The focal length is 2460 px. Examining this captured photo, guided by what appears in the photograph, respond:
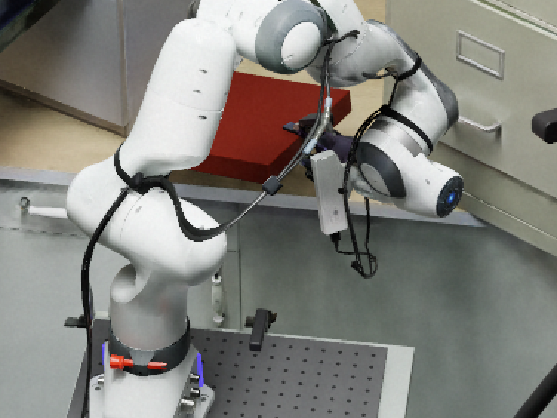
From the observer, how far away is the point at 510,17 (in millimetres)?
3729

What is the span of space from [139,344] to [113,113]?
701mm

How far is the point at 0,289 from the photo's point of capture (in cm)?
435.6

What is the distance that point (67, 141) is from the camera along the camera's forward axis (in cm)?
418.5

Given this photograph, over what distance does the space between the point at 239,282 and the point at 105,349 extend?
66.2cm

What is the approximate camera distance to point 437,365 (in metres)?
4.31

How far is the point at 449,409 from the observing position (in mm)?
4375

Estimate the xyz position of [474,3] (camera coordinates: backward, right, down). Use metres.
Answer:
(-3.761, 0.300, -0.313)

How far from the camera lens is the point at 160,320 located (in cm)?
351.1

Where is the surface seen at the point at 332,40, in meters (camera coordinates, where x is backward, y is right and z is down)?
(-3.458, 0.076, -0.236)

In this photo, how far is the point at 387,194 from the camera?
3735 mm

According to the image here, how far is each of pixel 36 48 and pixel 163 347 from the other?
0.80 meters

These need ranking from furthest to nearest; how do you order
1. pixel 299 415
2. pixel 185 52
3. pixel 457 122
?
pixel 457 122 > pixel 299 415 > pixel 185 52

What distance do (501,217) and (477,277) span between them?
0.651 ft

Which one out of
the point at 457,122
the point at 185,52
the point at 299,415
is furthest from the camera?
the point at 457,122

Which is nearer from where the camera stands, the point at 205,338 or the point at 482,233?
the point at 205,338

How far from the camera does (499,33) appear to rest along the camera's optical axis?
3759 millimetres

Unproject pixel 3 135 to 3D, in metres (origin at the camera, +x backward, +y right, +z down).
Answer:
(-4.197, -0.468, -0.125)

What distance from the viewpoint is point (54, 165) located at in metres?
4.14

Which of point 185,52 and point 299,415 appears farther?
point 299,415

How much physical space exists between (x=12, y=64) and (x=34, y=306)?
44.9cm

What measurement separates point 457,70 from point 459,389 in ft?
2.34

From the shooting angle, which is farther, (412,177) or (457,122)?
(457,122)
